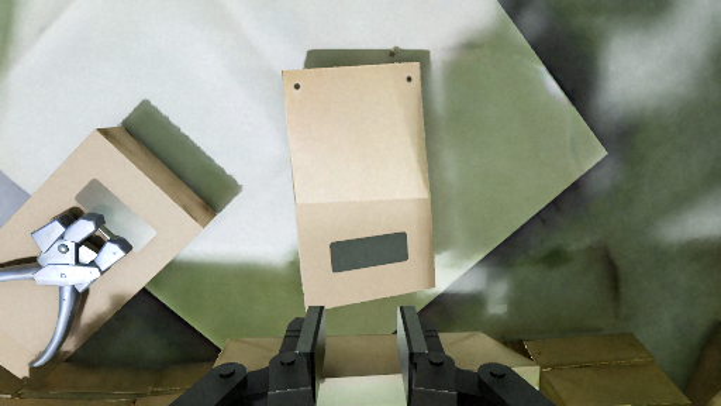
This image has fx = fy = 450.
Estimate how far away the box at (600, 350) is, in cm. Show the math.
Actual size ≈ 12.7 cm
Endpoints: (532, 356), (644, 347)
Apparent size = √((644 - 532)² + (356 - 347)²) = 112 px
Depth = focal length × actual size / apparent size = 450 × 12.7 / 112 = 51.0 cm
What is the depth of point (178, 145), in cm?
47.0
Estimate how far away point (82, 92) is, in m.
0.45
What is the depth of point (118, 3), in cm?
43.0
